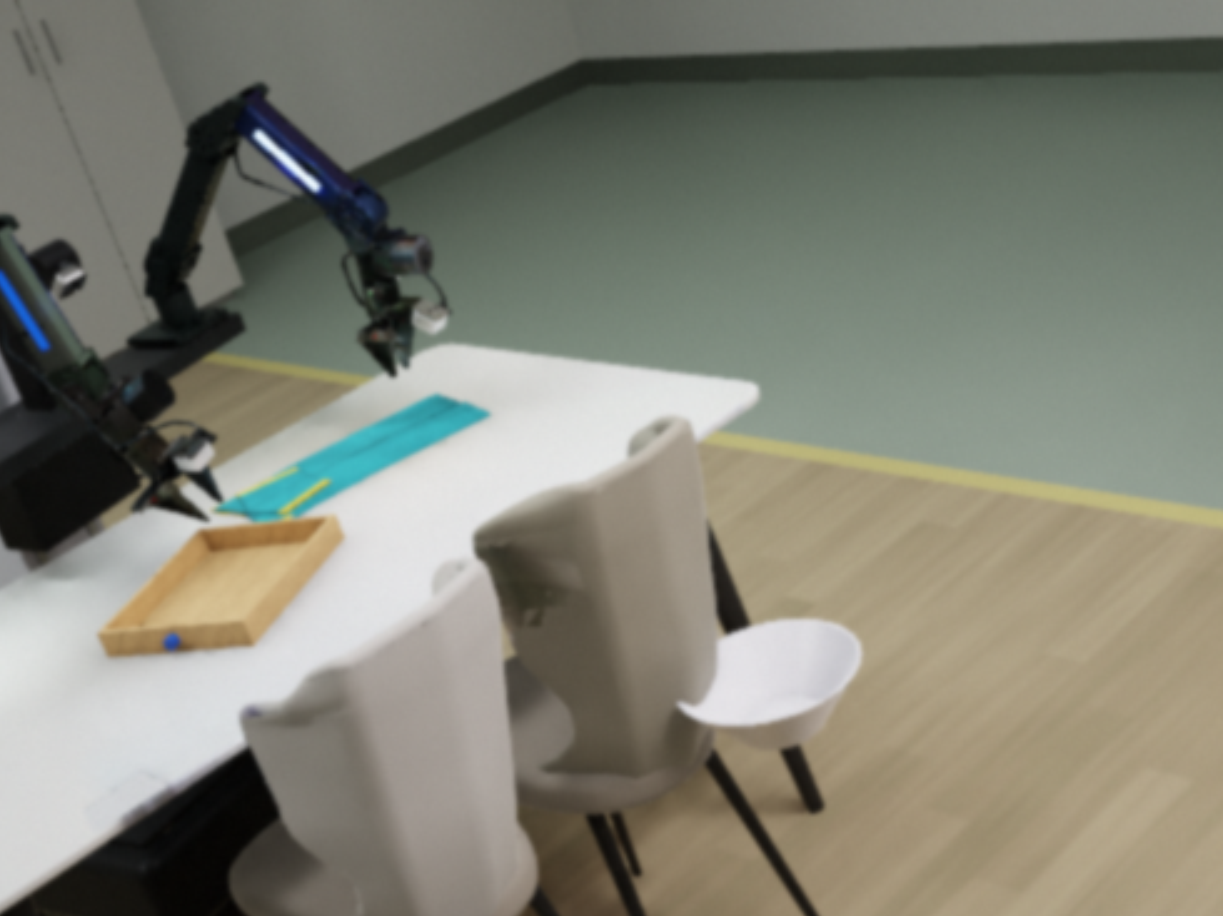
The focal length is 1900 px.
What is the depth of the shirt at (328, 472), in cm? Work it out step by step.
True size: about 40.2 cm
Edges: (244, 516), (464, 402)
Size in the image = sqrt((464 - 244)^2 + (516 - 402)^2) = 248 px
Depth = focal length * true size / size in the image = 1900 * 40.2 / 248 = 308.0 cm
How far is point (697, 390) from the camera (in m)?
2.84
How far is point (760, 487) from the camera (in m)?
4.27
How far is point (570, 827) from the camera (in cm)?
327.7
